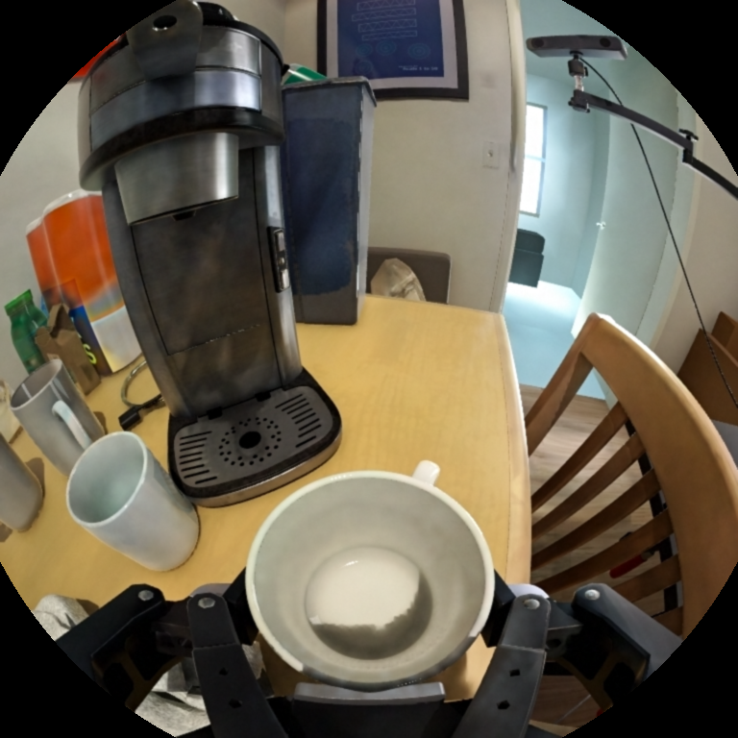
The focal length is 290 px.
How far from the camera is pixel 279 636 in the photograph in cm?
5.5

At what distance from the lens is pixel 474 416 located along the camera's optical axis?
0.927 feet

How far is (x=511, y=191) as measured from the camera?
2.908 ft

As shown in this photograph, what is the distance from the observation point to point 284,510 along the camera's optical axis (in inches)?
3.53

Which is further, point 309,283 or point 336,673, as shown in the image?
point 309,283

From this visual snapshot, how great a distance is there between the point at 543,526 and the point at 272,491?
35.1 centimetres

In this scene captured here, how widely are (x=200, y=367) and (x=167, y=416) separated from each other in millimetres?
114

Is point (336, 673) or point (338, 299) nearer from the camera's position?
point (336, 673)

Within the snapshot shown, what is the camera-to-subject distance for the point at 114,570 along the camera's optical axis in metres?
0.13

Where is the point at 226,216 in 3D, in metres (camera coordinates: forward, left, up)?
(0.176, 0.107, 0.114)

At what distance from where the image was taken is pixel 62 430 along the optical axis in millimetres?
164

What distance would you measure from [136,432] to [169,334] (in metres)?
0.16

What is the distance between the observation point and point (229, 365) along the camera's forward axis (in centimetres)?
24.5

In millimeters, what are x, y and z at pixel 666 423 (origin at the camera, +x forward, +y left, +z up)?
(153, -265, -48)

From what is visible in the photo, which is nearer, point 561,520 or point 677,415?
point 677,415

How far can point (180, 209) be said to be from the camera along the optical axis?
0.322 feet

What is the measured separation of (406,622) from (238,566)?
12.4 cm
